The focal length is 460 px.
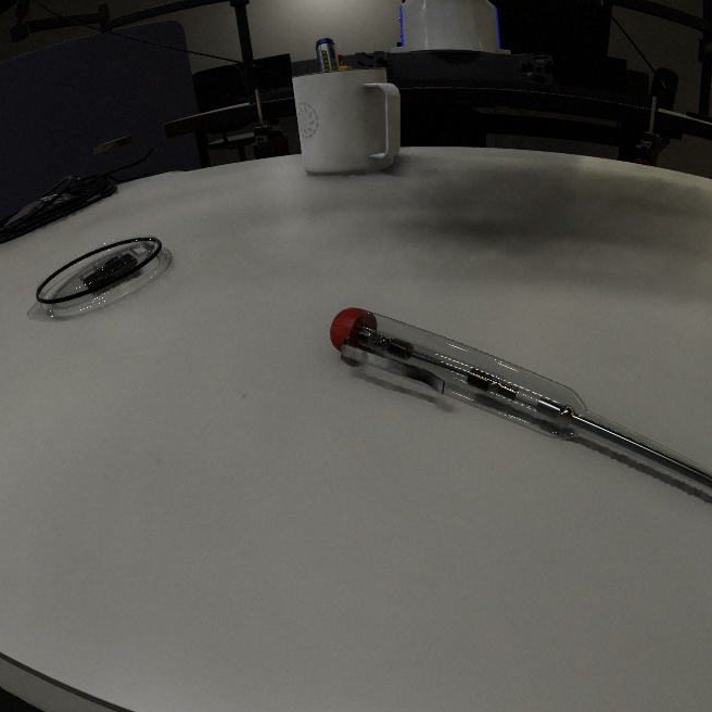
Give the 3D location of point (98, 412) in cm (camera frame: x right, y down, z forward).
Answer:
(-8.7, 1.7, 13.5)

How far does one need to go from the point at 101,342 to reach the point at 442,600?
0.170 m

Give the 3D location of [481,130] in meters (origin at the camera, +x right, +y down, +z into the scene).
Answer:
(0.216, -0.398, 0.713)

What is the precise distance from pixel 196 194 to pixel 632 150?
2.860 feet

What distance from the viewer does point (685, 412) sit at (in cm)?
11.1

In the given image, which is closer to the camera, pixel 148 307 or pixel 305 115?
pixel 148 307

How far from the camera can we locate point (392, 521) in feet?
0.306

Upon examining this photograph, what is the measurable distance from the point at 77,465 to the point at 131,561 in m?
0.045

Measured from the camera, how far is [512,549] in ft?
0.276

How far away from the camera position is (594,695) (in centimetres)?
5.6

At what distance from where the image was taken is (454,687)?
0.062 metres

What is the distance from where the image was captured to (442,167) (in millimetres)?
390

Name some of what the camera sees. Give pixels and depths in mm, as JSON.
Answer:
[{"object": "white mug", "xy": [353, 140], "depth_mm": 361}]

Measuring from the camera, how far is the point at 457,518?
0.092m

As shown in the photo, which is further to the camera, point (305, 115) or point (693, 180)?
point (693, 180)

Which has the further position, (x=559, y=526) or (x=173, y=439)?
(x=173, y=439)

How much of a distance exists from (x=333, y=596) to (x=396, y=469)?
3.6cm

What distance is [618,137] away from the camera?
781 millimetres
